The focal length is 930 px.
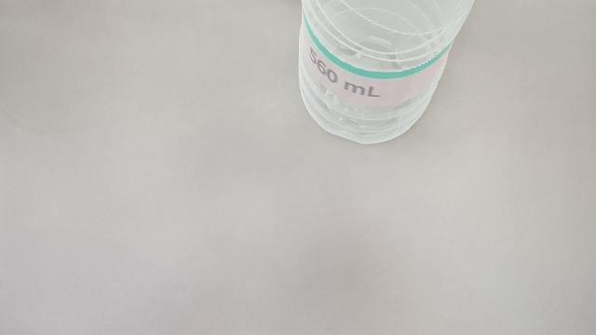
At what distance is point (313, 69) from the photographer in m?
0.372

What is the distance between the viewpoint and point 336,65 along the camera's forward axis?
1.129 ft

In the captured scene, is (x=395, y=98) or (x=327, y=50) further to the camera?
(x=395, y=98)

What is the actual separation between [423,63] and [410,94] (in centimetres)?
3.2

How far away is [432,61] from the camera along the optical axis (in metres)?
0.341

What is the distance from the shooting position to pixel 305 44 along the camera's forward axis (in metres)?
0.363

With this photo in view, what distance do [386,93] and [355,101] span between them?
0.018 m

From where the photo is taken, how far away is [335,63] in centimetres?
34.3

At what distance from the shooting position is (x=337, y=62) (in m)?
0.341

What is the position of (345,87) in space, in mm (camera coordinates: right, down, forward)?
(18, -31, 359)

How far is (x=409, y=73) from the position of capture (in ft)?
1.119

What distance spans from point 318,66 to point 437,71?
0.046m

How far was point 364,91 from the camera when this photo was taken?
0.357 meters

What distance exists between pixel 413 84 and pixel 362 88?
0.78 inches

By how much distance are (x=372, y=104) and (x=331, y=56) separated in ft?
0.129

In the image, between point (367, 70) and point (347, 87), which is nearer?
point (367, 70)

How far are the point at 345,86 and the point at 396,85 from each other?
0.068 ft

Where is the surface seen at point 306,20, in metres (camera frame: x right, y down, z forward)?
(0.003, -0.054, 0.341)

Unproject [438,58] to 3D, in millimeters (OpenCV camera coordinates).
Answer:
(51, -40, 342)

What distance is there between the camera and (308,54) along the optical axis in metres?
0.366

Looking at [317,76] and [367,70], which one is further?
[317,76]
